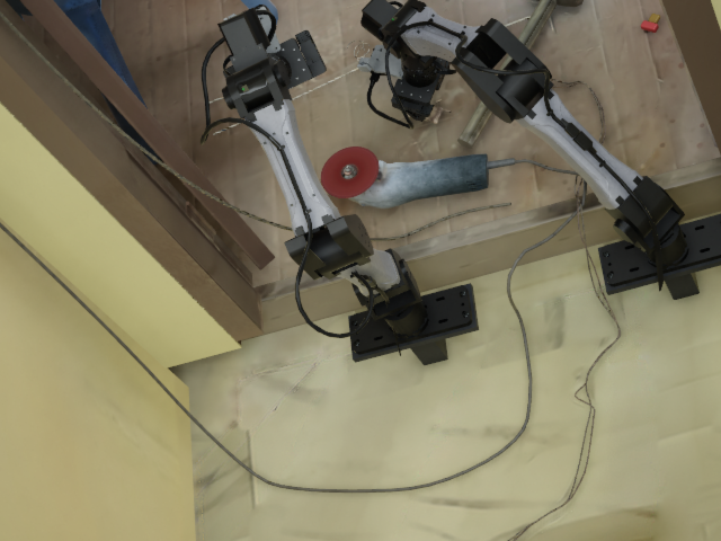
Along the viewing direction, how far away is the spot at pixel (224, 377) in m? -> Roughly 3.05 m.
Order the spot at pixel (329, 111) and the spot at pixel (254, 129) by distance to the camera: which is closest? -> The spot at pixel (254, 129).
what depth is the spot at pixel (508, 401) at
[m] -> Roughly 2.82 m.
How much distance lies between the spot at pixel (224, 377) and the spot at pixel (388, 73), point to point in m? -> Roughly 0.65 m.
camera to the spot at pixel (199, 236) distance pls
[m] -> Roughly 2.76 m.
